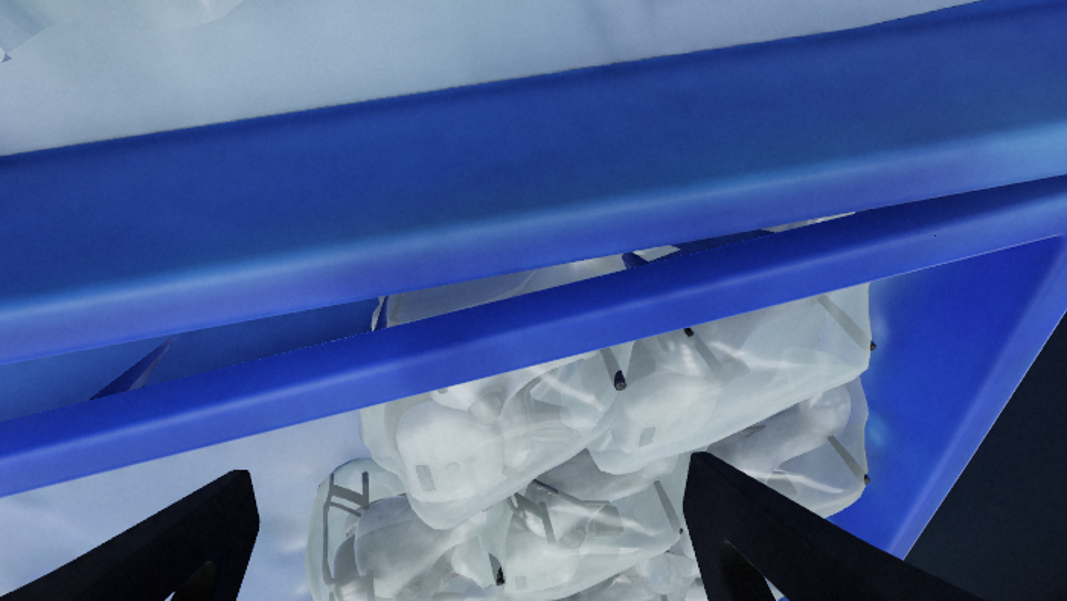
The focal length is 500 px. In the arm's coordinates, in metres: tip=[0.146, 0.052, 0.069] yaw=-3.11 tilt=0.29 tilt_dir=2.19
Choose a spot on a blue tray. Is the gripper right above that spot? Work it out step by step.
Blue tray: pixel (275, 197)
Where the gripper would land: (426, 186)
Error right in the picture ≈ -0.043 m
Error up in the picture ≈ 0.026 m (measured parallel to the ground, though from here the point appears below the landing spot)
Picture right, in the arm's axes = (cos(yaw), sin(yaw)) = (cos(-3.11), sin(-3.11)) = (-1.000, -0.032)
Picture up, in the arm's axes = (-sin(yaw), cos(yaw)) = (0.032, -1.000)
Move = error right × picture right + error up × picture up = -0.043 × (-1.000, -0.032) + 0.026 × (0.032, -1.000) = (0.044, -0.025) m
Target = tip + move = (0.146, 0.052) + (0.044, -0.025) = (0.190, 0.027) m
Distance to move = √(0.044² + (-0.025)²) = 0.051 m
Lined up (within 0.02 m)? 0.051 ≥ 0.02, so no
